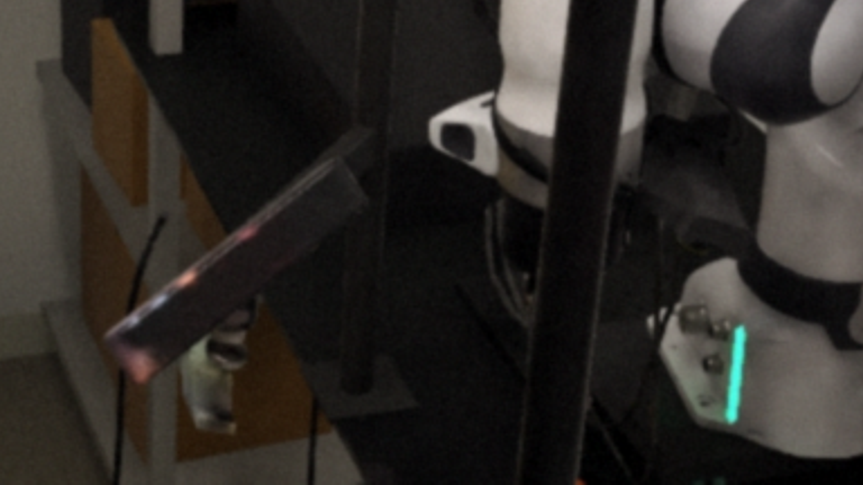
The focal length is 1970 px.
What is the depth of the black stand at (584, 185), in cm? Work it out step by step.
Actual size: about 2.7 cm
Edge pixels: (548, 182), (613, 189)
Apparent size = sqrt((613 - 548)^2 + (189 - 182)^2) = 65 px
Depth = focal length * actual size / apparent size = 1970 * 2.7 / 65 = 81.8 cm
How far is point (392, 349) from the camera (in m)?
1.648
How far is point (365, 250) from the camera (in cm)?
151.4
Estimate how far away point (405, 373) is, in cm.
161.5
